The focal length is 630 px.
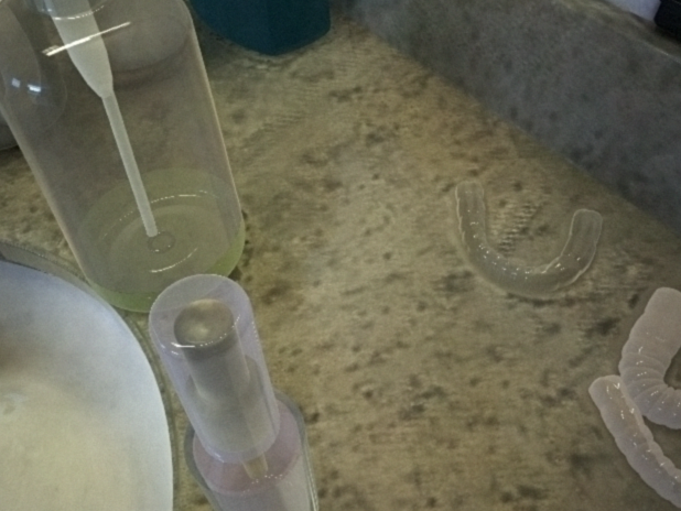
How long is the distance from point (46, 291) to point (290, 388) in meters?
0.161

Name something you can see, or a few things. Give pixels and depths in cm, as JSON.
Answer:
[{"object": "dental retainer", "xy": [662, 469], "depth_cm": 21.9}]

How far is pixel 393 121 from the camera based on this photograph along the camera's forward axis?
357 mm

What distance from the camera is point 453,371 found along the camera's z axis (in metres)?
0.257

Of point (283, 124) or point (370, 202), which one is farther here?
point (283, 124)

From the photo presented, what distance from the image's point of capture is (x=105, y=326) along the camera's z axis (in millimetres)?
324

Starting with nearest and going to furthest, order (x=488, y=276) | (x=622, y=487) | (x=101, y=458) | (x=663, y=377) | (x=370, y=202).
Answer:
(x=622, y=487)
(x=663, y=377)
(x=488, y=276)
(x=370, y=202)
(x=101, y=458)

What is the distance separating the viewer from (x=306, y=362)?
0.262 meters

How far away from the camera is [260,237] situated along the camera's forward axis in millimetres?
306

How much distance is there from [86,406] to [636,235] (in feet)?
1.029

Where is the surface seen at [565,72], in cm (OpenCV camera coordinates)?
(10.9, -8.9, 30.4)

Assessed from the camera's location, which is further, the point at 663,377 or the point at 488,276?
the point at 488,276

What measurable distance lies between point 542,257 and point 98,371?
9.70 inches

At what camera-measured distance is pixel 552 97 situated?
319 millimetres

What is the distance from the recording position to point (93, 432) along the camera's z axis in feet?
1.193

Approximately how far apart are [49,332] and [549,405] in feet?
0.899

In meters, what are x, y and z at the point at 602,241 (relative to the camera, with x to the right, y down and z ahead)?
(0.124, -0.007, 0.298)

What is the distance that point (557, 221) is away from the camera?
1.006 feet
